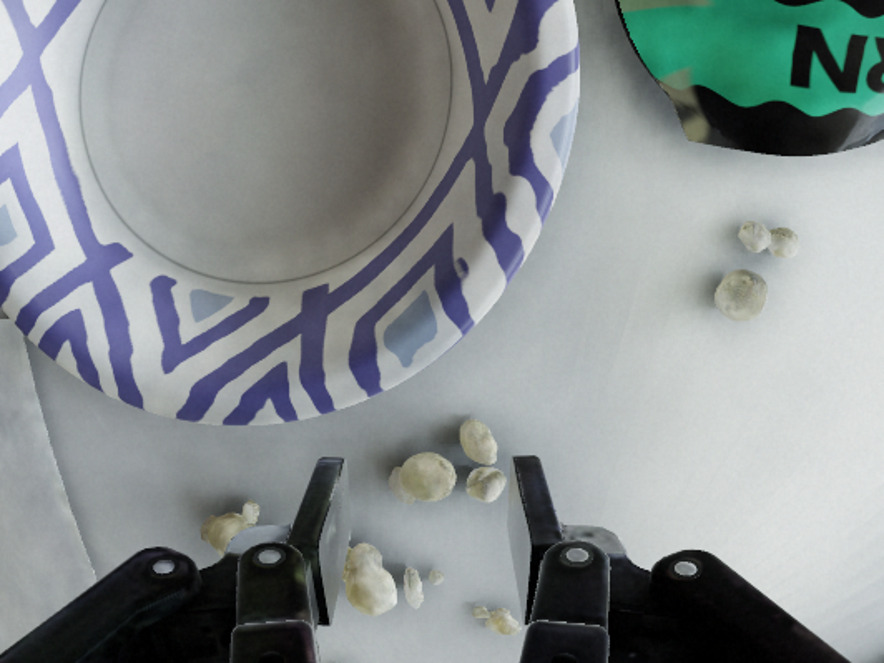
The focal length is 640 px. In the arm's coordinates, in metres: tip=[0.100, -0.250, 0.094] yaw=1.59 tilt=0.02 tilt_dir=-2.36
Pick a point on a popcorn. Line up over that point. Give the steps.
Popcorn: at (414, 481)
Going straight down, the gripper lands at: (428, 478)
Error right in the image ≈ -0.004 m
Error up in the image ≈ -0.002 m
Image right, in the arm's axes = (cos(yaw), sin(yaw)) = (cos(1.59), sin(1.59)) = (-0.019, 1.000)
Image up, in the arm's axes = (-sin(yaw), cos(yaw)) = (-1.000, -0.019)
Move = error right * image right + error up * image up = -0.004 * (-0.019, 1.000) + (-0.002) * (-1.000, -0.019) = (0.002, -0.004) m
New position = tip + move = (0.100, -0.250) + (0.002, -0.004) = (0.102, -0.254) m
Distance to move = sqrt(0.002^2 + (-0.004)^2) = 0.004 m
Lined up already (within 0.02 m)? 0.004 < 0.02, so yes
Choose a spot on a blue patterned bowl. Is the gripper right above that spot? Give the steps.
Blue patterned bowl: at (211, 30)
Going straight down, the gripper lands at: (428, 478)
Error right in the image ≈ -0.056 m
Error up in the image ≈ 0.112 m
Image right, in the arm's axes = (cos(yaw), sin(yaw)) = (cos(1.59), sin(1.59)) = (-0.019, 1.000)
Image up, in the arm's axes = (-sin(yaw), cos(yaw)) = (-1.000, -0.019)
Move = error right * image right + error up * image up = -0.056 * (-0.019, 1.000) + 0.112 * (-1.000, -0.019) = (-0.111, -0.058) m
New position = tip + move = (0.100, -0.250) + (-0.111, -0.058) = (-0.011, -0.308) m
Distance to move = sqrt((-0.111)^2 + (-0.058)^2) = 0.125 m
Lined up (within 0.02 m)? 0.125 >= 0.02, so no
